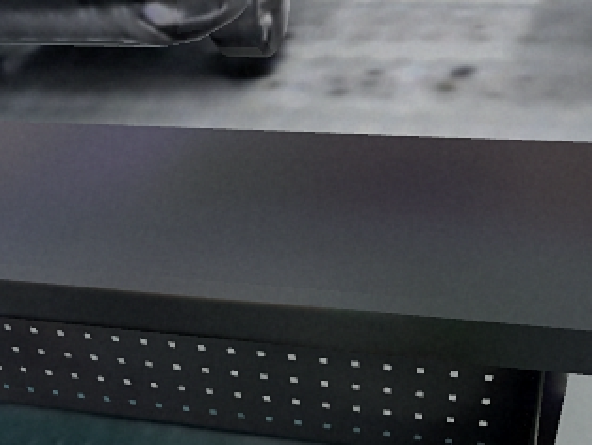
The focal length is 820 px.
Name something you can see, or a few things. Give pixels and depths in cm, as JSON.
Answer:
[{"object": "dark grey panel", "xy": [498, 225], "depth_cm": 66.8}]

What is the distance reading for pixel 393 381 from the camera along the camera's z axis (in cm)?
93.7

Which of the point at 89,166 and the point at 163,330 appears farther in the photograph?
the point at 89,166

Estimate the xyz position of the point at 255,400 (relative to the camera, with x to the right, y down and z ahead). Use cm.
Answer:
(-5.0, 22.2, 100.6)

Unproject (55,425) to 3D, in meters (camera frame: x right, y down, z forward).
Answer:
(-0.324, 0.273, 1.079)

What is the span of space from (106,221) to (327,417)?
423 mm

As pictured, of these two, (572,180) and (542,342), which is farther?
(572,180)

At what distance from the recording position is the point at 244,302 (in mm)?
610

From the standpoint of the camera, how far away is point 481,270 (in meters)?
0.620

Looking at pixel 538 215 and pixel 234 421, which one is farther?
pixel 234 421

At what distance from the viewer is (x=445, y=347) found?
23.31 inches

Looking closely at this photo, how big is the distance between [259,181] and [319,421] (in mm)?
383

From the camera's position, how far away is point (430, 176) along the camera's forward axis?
73.9cm

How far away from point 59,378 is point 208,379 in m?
0.214

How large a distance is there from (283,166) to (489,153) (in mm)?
189

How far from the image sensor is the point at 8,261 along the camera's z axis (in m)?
0.674

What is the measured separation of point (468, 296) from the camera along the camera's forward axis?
595 mm

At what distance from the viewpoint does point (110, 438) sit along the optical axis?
1.053m
